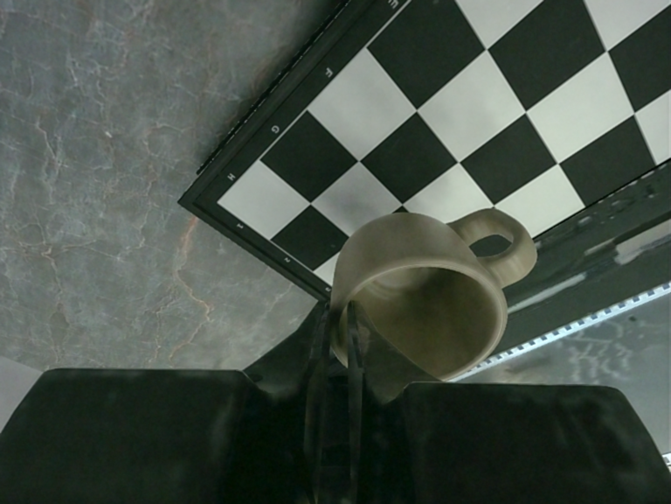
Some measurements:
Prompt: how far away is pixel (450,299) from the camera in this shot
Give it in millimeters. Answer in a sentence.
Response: Along the camera's viewing axis, pixel (450,299) is 170mm out.

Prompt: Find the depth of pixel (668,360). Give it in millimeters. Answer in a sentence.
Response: From the viewpoint of this photo, pixel (668,360) is 347mm away.

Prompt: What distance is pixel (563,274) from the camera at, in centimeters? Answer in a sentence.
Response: The camera sees pixel (563,274) at a depth of 27.6cm.

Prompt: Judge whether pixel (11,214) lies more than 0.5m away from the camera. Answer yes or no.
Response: No.

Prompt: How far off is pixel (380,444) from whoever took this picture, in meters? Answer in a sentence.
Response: Pixel (380,444) appears at a camera distance of 0.052m.

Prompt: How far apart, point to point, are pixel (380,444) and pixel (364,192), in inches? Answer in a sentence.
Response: The direct distance between pixel (380,444) and pixel (364,192) works out to 6.0in.

